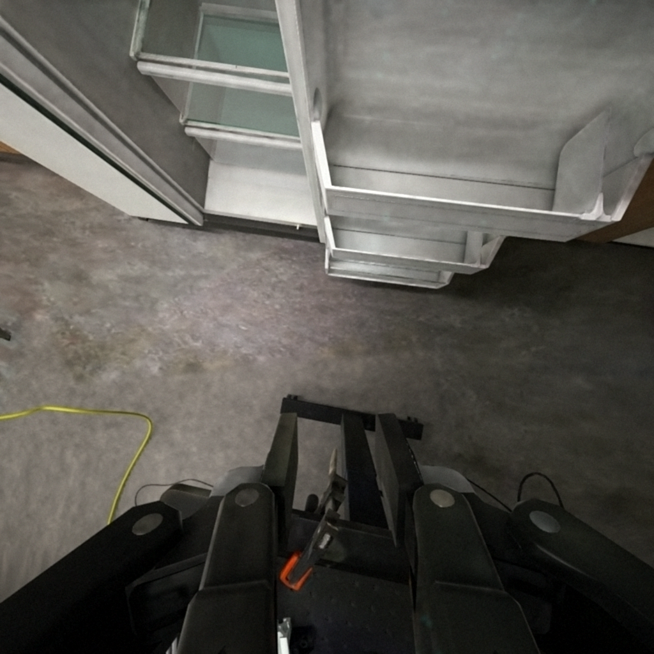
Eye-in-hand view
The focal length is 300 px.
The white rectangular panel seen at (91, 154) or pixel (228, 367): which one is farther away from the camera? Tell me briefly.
Pixel (228, 367), it's more distant.
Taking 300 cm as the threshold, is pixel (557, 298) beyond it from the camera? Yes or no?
no
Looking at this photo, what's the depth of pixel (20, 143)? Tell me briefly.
Depth: 77 cm.
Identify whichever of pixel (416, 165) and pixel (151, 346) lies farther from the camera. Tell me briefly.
Farther: pixel (151, 346)
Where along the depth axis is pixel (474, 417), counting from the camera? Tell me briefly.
133 cm.
